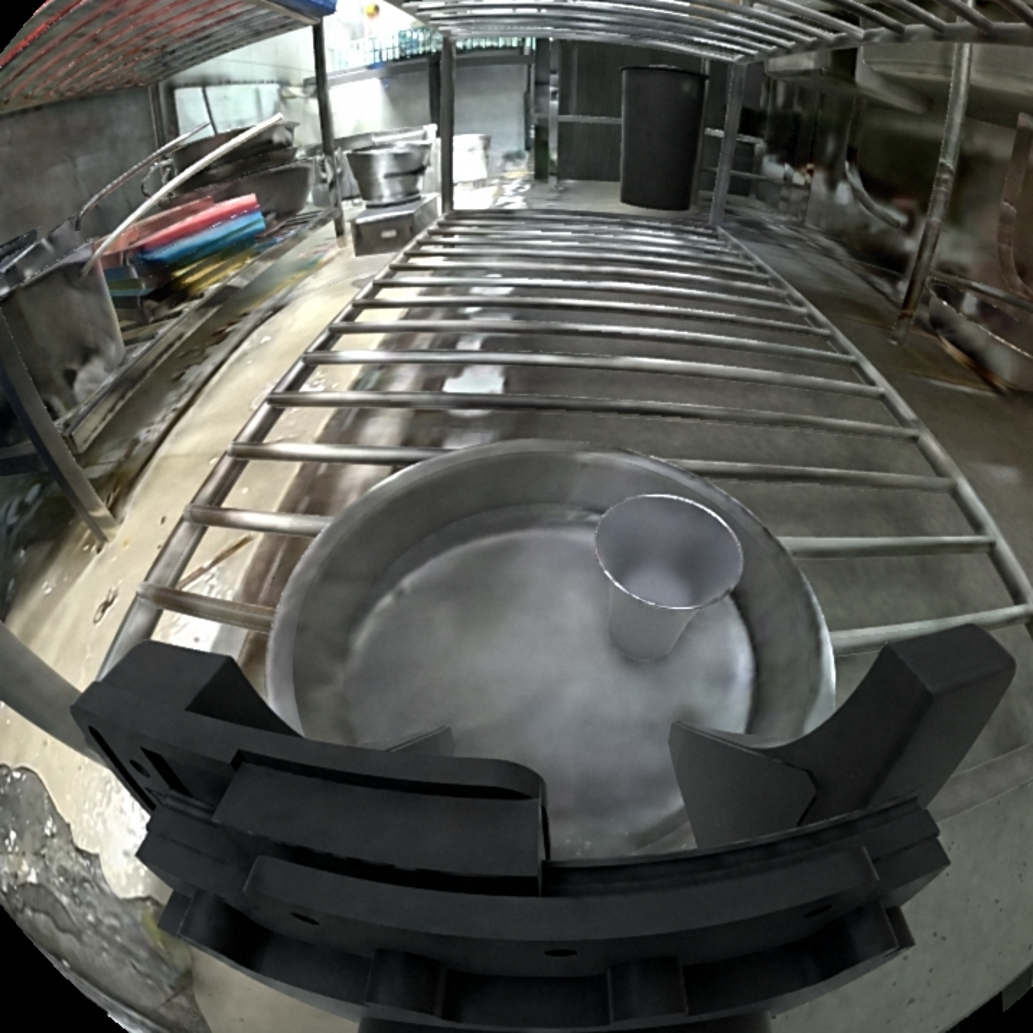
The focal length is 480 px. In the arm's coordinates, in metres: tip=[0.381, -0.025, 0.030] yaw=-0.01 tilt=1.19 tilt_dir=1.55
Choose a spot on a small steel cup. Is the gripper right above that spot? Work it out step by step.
Small steel cup: at (678, 540)
Spot straight below the gripper: (557, 773)
Gap right in the image ≈ 0.057 m
Gap up in the image ≈ 0.095 m
Image right, in the arm's axes = (cos(yaw), sin(yaw)) = (cos(-0.01), sin(-0.01)) = (1.000, -0.010)
Image up, in the arm's axes = (-sin(yaw), cos(yaw)) = (0.010, 1.000)
Move = gap right × image right + gap up × image up = 0.057 × (1.000, -0.010) + 0.095 × (0.010, 1.000) = (0.058, 0.094) m
New position = tip + move = (0.381, -0.025) + (0.058, 0.094) = (0.439, 0.069) m
Distance to move = √(0.058² + 0.094²) = 0.110 m
Lined up (within 0.02 m)? 0.110 ≥ 0.02, so no
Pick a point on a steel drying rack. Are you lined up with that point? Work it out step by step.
Steel drying rack: at (165, 566)
Spot straight below the gripper: (557, 773)
Gap right in the image ≈ -0.277 m
Gap up in the image ≈ 0.104 m
Image right, in the arm's axes = (cos(yaw), sin(yaw)) = (cos(-0.01), sin(-0.01)) = (1.000, -0.010)
Image up, in the arm's axes = (-sin(yaw), cos(yaw)) = (0.010, 1.000)
Move = gap right × image right + gap up × image up = -0.277 × (1.000, -0.010) + 0.104 × (0.010, 1.000) = (-0.276, 0.107) m
New position = tip + move = (0.381, -0.025) + (-0.276, 0.107) = (0.105, 0.082) m
Distance to move = √((-0.276)² + 0.107²) = 0.296 m
Lined up (within 0.02 m)? 0.296 ≥ 0.02, so no
